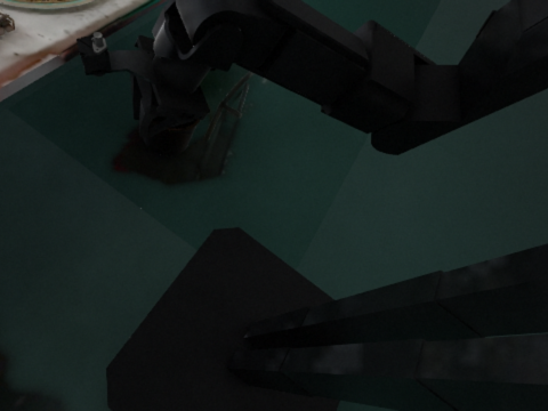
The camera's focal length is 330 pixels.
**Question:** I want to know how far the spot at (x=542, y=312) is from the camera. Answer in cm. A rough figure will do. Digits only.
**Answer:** 34

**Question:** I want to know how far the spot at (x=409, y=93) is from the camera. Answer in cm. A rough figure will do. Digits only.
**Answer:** 42

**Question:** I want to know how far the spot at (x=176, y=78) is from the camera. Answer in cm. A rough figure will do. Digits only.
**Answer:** 34

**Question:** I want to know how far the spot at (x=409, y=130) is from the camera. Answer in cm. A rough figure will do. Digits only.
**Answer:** 46

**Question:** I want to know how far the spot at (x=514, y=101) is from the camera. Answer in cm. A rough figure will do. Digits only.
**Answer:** 39

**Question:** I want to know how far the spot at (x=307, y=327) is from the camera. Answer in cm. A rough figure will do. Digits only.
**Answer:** 65

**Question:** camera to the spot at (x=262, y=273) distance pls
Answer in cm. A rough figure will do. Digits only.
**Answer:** 106

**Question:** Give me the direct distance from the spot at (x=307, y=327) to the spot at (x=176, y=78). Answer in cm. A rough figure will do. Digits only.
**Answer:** 51

